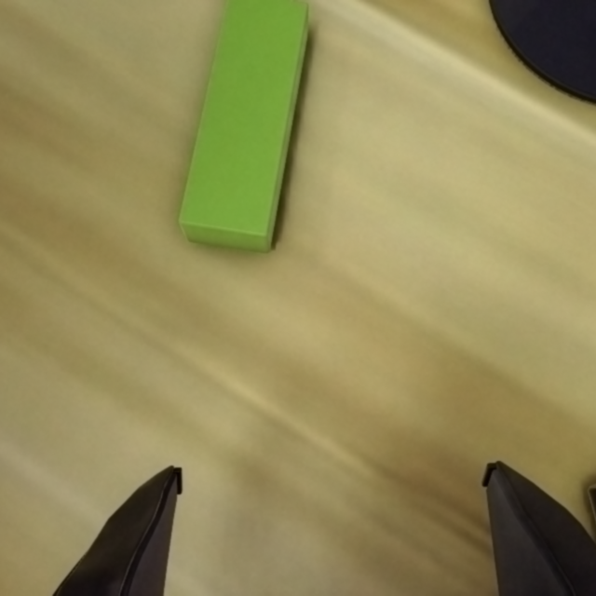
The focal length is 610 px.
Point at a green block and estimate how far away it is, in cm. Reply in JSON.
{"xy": [243, 217], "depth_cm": 15.8}
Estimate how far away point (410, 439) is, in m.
0.159
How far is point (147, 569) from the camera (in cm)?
8.0
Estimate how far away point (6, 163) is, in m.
0.176
